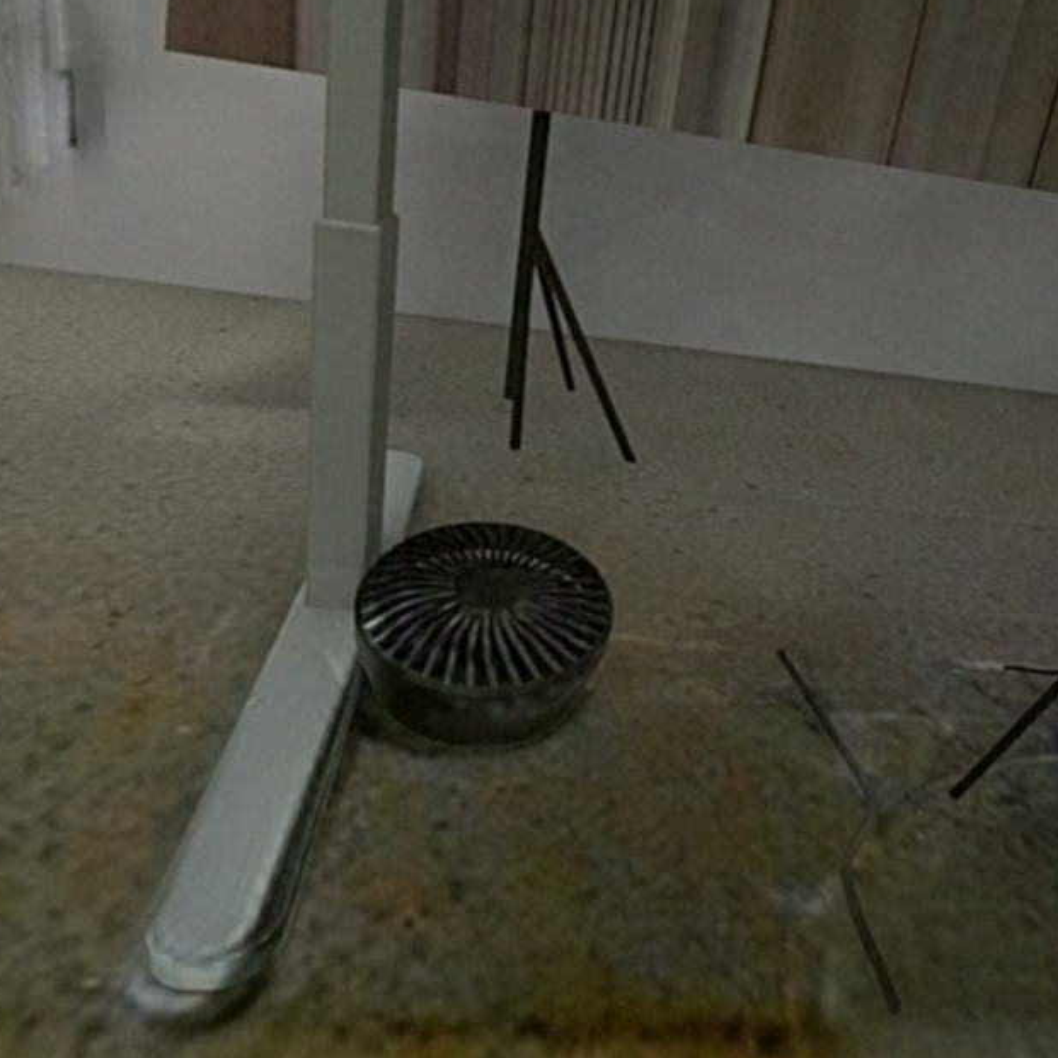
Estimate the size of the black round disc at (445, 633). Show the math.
True span: about 19.3 cm
Opposite edges: (354, 633), (609, 633)
Apparent span = 609 - 354 = 255 px
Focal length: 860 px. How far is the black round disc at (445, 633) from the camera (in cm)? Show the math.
Depth = focal length * true span / apparent span = 860 * 19.3 / 255 = 65.1 cm
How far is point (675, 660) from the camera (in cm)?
78.8
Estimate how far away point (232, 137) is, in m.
1.597
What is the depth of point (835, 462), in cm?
132.8
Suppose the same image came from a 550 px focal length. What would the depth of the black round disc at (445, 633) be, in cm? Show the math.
Depth = focal length * true span / apparent span = 550 * 19.3 / 255 = 41.6 cm
